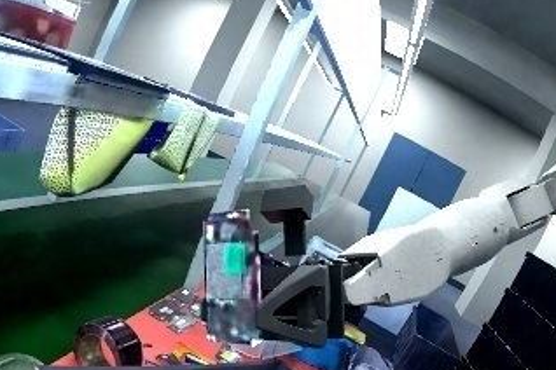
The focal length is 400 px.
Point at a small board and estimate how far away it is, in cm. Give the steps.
Position in the image: (231, 302)
Endpoints: (230, 211), (234, 343)
Apparent size = sqrt((234 - 230)**2 + (343 - 211)**2) = 132 px
Real size ~ 9.4 cm
Distance from the camera = focal length * real size / apparent size = 400 * 9.4 / 132 = 28.5 cm
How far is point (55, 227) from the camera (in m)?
0.948
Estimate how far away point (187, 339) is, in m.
0.794
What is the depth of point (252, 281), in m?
0.269
